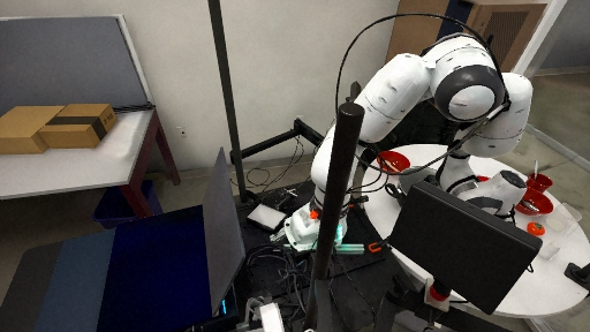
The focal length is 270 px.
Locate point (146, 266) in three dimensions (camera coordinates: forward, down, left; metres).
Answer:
(0.761, 0.286, 0.419)

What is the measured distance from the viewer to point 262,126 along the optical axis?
2143 mm

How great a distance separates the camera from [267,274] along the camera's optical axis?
865 millimetres

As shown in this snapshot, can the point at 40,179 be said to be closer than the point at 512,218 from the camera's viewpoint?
No

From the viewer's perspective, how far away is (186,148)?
212.7 centimetres

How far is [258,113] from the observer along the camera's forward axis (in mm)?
2062

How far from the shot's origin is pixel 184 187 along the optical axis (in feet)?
7.33

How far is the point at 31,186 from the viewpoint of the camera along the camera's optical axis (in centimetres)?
124.1

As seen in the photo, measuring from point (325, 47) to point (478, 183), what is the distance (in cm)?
142.9

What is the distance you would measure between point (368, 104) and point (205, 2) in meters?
1.40

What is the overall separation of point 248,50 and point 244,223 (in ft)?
3.99

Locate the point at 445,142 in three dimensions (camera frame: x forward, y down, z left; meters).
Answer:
(1.755, -0.154, -0.982)

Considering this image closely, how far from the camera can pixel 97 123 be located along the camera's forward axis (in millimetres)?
1477

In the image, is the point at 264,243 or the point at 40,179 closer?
the point at 264,243

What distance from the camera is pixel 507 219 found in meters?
0.79

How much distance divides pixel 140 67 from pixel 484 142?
71.13 inches
